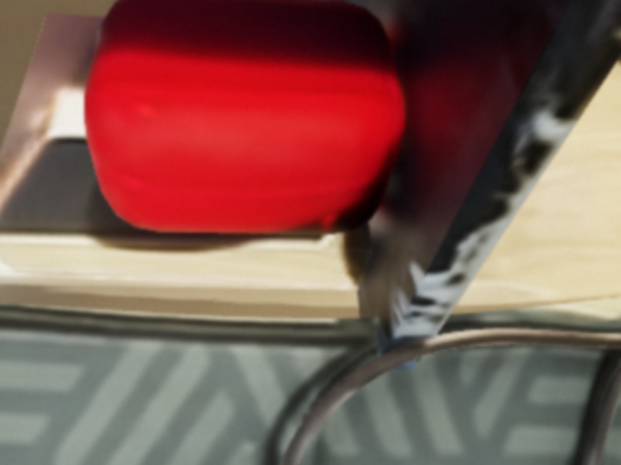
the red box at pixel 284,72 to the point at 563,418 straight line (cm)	10.2
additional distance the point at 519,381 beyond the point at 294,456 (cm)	3.0
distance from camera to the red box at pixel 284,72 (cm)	11.0
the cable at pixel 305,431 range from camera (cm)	11.4
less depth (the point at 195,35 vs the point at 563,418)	point at 195,35
